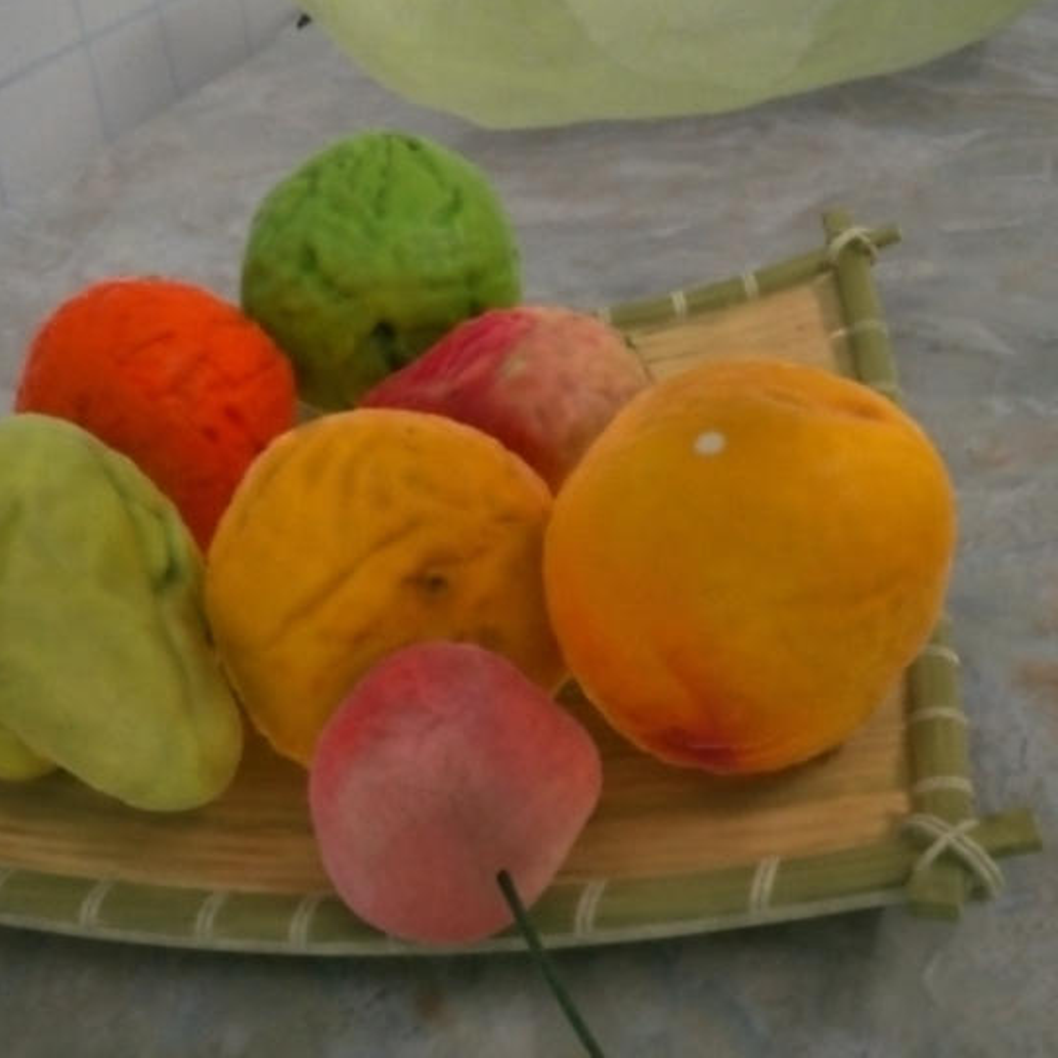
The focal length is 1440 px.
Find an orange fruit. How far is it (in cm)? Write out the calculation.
Position in the image: (777, 599)
Edges: (619, 731), (874, 391)
Size in the image = √((874 − 619)² + (731 − 391)²) = 425 px
Real size ≈ 6.7 cm
Distance = focal length × real size ÷ size in the image = 1440 × 6.7 ÷ 425 = 22.7 cm
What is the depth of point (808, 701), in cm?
21.7
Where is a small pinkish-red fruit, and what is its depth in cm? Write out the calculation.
Position in the image: (427, 748)
Edges: (435, 942), (571, 717)
Size in the image = √((571 − 435)² + (942 − 717)²) = 263 px
Real size ≈ 3.8 cm
Distance = focal length × real size ÷ size in the image = 1440 × 3.8 ÷ 263 = 20.8 cm
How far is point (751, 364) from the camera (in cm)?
23.6
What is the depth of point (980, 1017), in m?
0.21
